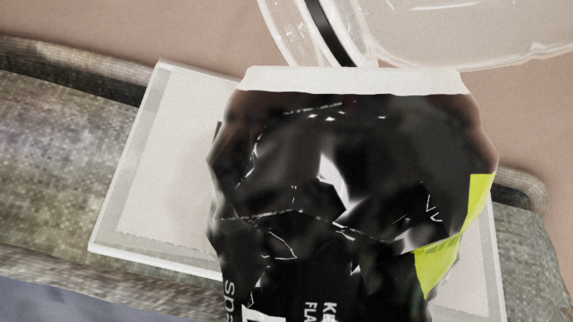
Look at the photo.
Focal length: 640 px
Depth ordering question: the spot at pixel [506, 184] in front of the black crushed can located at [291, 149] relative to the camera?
Nope.
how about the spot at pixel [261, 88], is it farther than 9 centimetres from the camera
Yep.
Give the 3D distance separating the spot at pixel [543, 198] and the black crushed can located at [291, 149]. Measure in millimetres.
167 millimetres.
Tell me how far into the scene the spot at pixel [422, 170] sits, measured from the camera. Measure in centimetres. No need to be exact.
12 centimetres.
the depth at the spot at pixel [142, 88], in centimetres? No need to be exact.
23 centimetres.
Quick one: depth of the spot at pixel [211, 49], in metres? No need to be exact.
0.23 metres.
